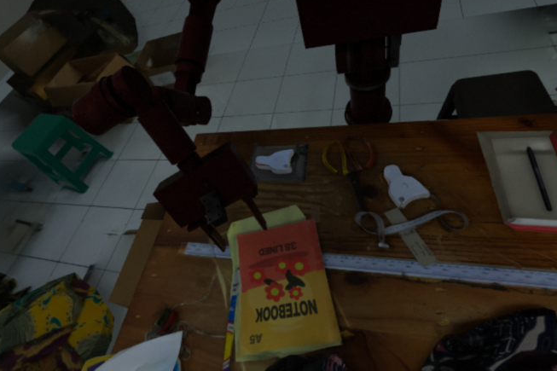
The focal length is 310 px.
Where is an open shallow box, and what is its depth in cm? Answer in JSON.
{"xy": [507, 172], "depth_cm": 53.5}
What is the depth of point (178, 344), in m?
0.510
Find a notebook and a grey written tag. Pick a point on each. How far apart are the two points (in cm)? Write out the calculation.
Notebook: at (287, 291), depth ~ 52.5 cm
Grey written tag: at (418, 250), depth ~ 50.6 cm
Gap across the image ~ 22.6 cm
Depth gap = 52.5 - 50.6 = 1.9 cm
Distance = sqrt(gap across the image**2 + depth gap**2) = sqrt(22.6**2 + 1.9**2) = 22.7 cm
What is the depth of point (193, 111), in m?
0.598
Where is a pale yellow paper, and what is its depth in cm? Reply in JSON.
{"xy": [289, 212], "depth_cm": 61.7}
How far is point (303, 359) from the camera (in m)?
0.447
